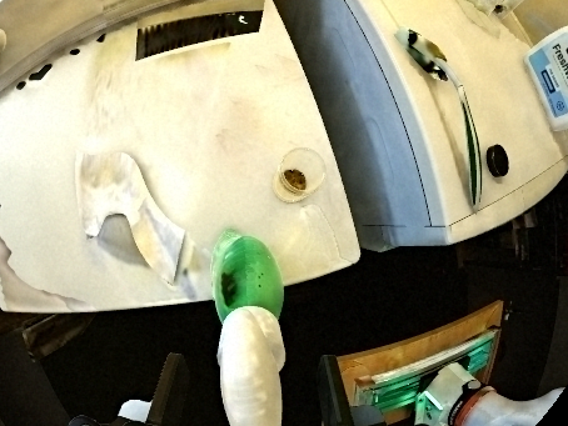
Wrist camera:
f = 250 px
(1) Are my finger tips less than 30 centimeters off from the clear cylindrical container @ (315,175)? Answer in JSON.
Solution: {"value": true}
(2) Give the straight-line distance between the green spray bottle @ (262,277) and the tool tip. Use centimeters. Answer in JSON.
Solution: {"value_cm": 6.2}
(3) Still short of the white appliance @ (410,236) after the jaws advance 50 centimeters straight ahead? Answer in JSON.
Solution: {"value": false}
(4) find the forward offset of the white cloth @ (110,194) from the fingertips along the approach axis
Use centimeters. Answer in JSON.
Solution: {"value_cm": 21.8}
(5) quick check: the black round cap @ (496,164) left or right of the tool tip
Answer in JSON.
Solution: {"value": "right"}
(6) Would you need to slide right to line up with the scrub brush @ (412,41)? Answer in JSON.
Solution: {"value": true}
